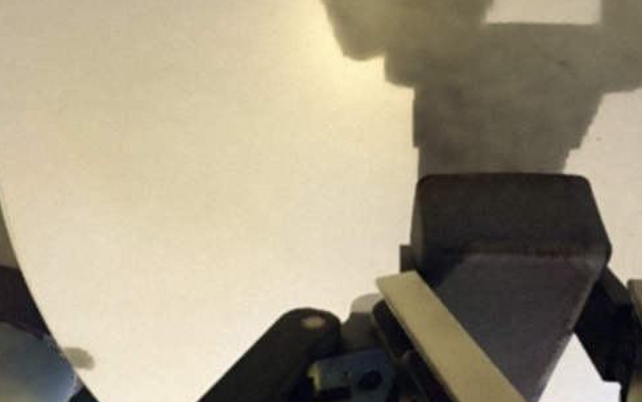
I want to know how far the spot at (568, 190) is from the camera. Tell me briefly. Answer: The camera is separated from the spot at (568, 190) by 5 in.
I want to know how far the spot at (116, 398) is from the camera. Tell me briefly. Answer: The camera is separated from the spot at (116, 398) by 13 in.
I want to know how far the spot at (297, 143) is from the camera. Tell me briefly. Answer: The camera is separated from the spot at (297, 143) by 8 in.
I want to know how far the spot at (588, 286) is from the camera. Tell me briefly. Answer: The camera is separated from the spot at (588, 286) by 5 in.
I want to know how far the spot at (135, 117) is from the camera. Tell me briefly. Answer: The camera is separated from the spot at (135, 117) by 8 in.
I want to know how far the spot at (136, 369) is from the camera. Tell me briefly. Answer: The camera is separated from the spot at (136, 369) by 12 in.
